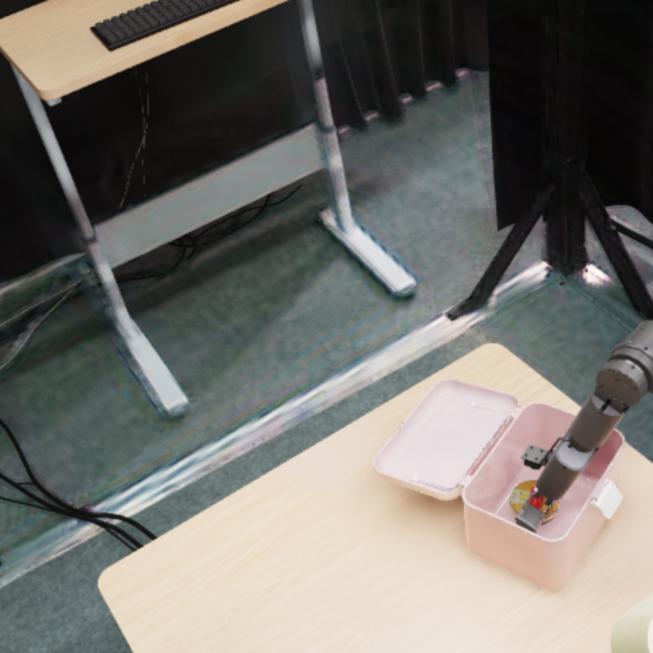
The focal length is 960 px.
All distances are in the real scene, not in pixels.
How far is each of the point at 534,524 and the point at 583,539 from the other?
0.074m

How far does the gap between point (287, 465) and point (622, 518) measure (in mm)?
530

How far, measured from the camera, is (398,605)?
4.476 feet

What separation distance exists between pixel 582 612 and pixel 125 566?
27.07 inches

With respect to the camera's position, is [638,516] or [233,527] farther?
[233,527]

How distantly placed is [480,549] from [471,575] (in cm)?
4.2

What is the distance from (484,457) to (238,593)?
0.417m

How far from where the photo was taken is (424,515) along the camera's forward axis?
147.2 centimetres

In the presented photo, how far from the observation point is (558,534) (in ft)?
4.621

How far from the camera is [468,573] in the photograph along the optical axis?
4.546 ft

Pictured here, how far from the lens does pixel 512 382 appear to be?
64.79 inches

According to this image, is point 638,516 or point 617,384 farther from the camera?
point 638,516

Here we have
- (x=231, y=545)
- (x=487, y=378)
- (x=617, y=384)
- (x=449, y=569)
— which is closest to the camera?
(x=617, y=384)

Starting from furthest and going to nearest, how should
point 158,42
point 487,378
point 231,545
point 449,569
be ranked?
point 158,42 > point 487,378 > point 231,545 > point 449,569

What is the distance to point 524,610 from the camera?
52.30 inches

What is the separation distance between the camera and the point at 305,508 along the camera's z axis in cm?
151.7

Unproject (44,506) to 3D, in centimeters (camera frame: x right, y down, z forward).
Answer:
(-71.1, 45.4, 239.4)

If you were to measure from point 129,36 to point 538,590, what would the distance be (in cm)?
139.7

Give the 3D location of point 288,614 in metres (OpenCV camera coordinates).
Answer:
(-0.054, 0.418, 1.380)

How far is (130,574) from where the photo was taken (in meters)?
1.475

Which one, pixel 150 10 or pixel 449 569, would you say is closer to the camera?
pixel 449 569

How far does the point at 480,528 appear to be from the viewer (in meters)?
1.342

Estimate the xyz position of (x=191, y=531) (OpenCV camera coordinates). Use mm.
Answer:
(-216, 327, 1518)
